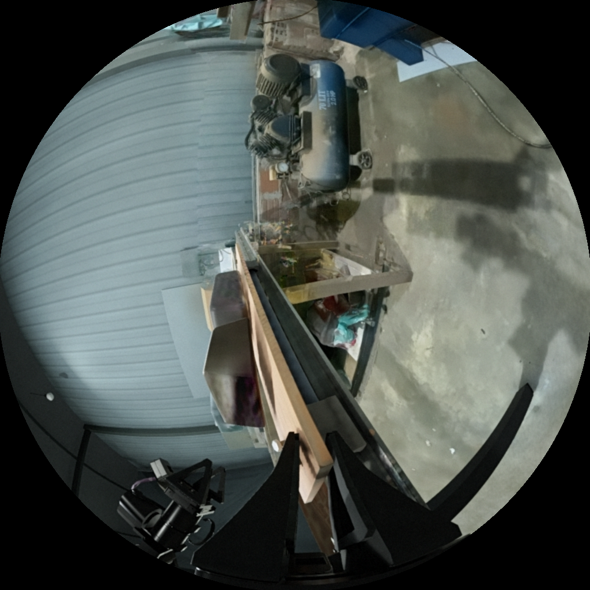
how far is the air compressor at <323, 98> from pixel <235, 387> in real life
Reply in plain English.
133.4 cm
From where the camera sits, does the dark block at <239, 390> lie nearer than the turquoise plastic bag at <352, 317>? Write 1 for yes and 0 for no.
1
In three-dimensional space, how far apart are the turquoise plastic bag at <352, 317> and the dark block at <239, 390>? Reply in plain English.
About 92.9 cm apart.
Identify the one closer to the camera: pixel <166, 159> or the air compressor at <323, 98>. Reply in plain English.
The air compressor at <323, 98> is closer to the camera.
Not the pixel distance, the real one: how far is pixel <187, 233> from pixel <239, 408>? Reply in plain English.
They're about 149.0 cm apart.
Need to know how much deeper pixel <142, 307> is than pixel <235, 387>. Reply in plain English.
126.1 cm farther.
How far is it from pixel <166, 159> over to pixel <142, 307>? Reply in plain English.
Approximately 119.6 cm.
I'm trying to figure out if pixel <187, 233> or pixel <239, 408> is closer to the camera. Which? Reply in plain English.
It's pixel <239, 408>.
